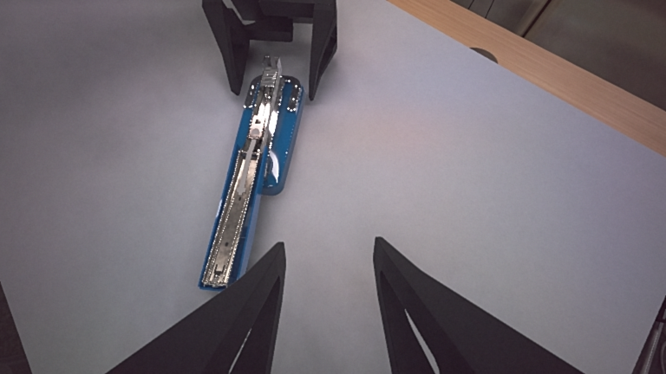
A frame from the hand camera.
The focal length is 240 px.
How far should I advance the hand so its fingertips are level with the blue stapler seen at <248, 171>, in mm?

97

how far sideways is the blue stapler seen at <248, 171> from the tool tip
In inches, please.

left: 2.6

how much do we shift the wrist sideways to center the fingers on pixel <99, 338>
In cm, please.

left: 16.4

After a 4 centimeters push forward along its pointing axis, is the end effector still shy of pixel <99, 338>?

no

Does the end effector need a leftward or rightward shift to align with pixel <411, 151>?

right

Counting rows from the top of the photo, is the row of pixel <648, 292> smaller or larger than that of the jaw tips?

larger

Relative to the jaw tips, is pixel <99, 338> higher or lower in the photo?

lower

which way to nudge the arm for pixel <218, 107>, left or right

left

